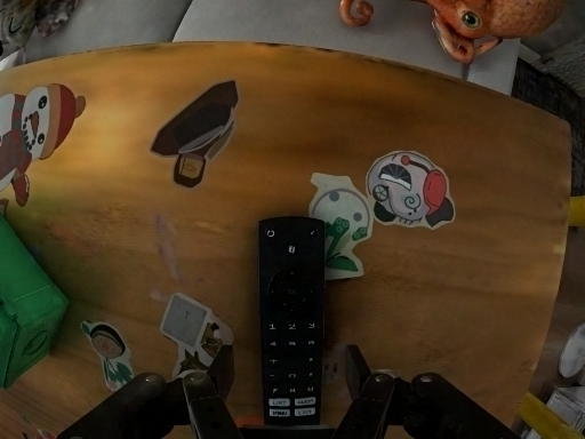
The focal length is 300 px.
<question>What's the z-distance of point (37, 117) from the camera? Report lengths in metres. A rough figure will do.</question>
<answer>~0.17 metres.</answer>
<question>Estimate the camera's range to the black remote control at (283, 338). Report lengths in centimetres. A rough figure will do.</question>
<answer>~16 centimetres.</answer>
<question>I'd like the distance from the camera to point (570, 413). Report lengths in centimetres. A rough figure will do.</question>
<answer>~88 centimetres.</answer>
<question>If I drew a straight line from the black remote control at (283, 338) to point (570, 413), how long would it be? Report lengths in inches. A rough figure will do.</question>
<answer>~76 inches.</answer>
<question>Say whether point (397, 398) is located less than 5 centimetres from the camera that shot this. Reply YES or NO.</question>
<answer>NO.</answer>
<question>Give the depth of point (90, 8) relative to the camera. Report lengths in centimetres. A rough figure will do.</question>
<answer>~67 centimetres.</answer>
